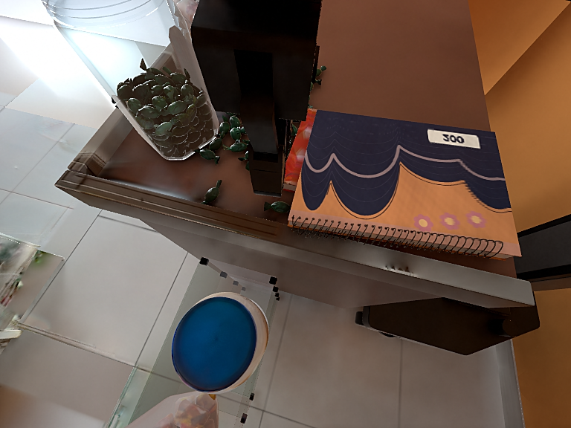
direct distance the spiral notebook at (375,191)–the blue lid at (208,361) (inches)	12.8
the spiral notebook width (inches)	10.8
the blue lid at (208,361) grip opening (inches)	4.7
